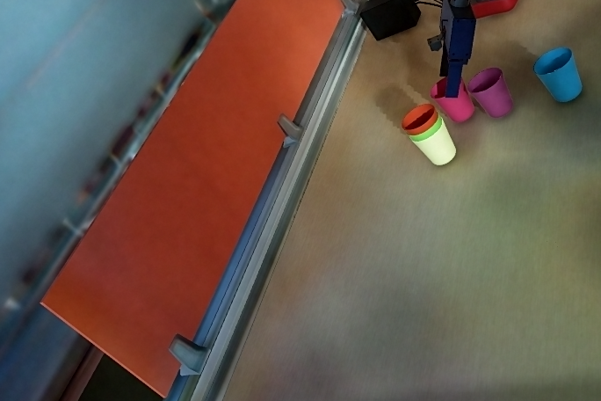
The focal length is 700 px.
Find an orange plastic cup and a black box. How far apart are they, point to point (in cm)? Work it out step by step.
Orange plastic cup: pixel (412, 120), depth ≈ 144.7 cm
Black box: pixel (387, 9), depth ≈ 198.3 cm
Gap in the image plane ≈ 38.1 cm
Depth gap = 198.3 − 144.7 = 53.6 cm
Straight-line distance = √(gap in the image plane² + depth gap²) = √(38.1² + 53.6²) = 65.8 cm
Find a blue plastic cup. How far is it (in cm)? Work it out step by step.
Location: (553, 66)
Edges: (546, 52), (578, 94)
Size in the image = √((578 − 546)² + (94 − 52)²) = 53 px
Actual size ≈ 10.4 cm
Depth = focal length × actual size ÷ size in the image = 700 × 10.4 ÷ 53 = 137.4 cm
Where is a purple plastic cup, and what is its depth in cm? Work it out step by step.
Location: (490, 98)
Edges: (480, 72), (502, 115)
Size in the image = √((502 − 480)² + (115 − 72)²) = 48 px
Actual size ≈ 10.4 cm
Depth = focal length × actual size ÷ size in the image = 700 × 10.4 ÷ 48 = 151.7 cm
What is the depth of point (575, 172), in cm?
121.7
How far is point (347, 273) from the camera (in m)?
1.391
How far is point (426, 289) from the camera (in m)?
1.228
